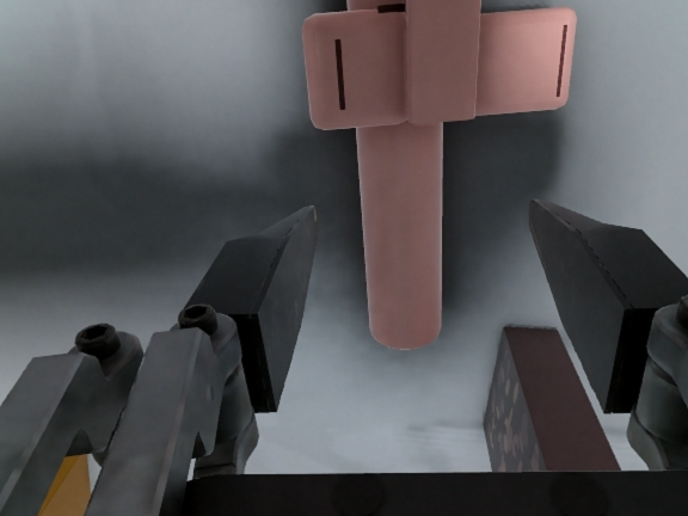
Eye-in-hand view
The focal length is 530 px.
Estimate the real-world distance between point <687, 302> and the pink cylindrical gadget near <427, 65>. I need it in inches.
Around 3.5 in.
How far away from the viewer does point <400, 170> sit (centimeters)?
I'd estimate 15.8 cm.
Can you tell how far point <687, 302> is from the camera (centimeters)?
The depth is 6.7 cm.
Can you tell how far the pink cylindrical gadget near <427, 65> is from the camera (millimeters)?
That's 133 mm.
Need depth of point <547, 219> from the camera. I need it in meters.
Point <547, 219> sits about 0.115 m away.
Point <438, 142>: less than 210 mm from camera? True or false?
True.
